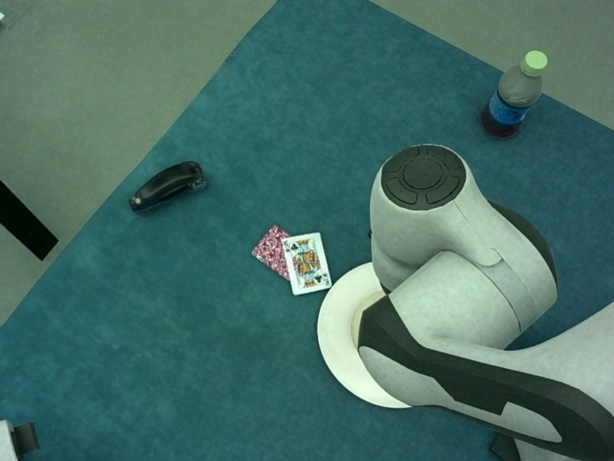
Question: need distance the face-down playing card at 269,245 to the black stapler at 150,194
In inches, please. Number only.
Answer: 7.3

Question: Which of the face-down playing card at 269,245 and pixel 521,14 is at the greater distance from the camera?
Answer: pixel 521,14

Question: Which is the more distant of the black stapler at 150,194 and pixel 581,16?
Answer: pixel 581,16

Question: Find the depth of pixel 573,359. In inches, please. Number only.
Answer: 14.9

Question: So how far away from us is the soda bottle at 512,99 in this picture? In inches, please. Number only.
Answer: 37.2

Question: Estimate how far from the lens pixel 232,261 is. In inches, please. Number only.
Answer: 37.3

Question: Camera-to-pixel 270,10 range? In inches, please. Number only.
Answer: 43.9

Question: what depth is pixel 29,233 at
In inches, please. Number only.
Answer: 62.6

